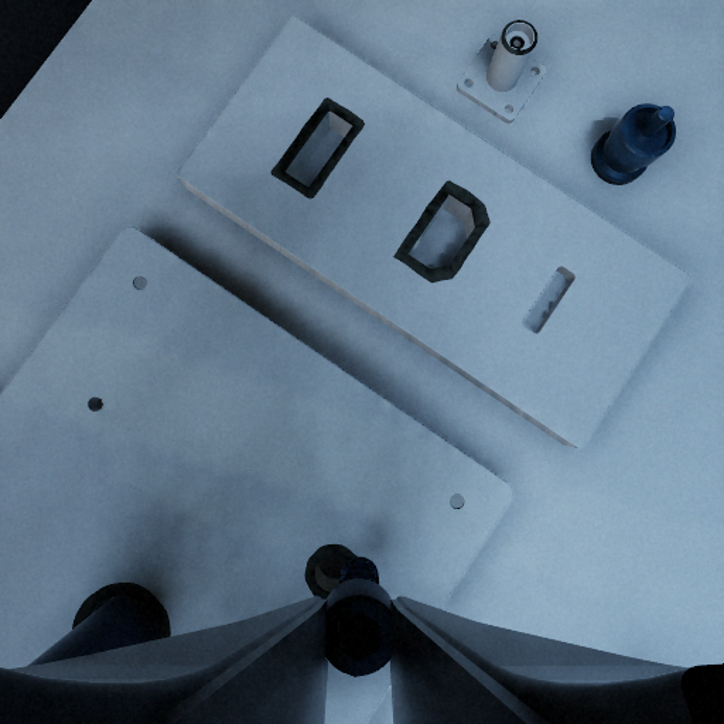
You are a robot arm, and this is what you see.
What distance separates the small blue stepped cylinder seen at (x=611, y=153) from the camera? The small blue stepped cylinder seen at (x=611, y=153) sits about 125 millimetres away.
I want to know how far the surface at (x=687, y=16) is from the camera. Close to 135 millimetres.
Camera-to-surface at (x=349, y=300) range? Around 129 millimetres.
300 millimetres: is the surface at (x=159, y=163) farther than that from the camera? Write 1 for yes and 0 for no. 0
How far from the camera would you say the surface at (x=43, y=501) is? The surface at (x=43, y=501) sits about 117 millimetres away.
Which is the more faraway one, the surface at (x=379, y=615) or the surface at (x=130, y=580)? It's the surface at (x=130, y=580).
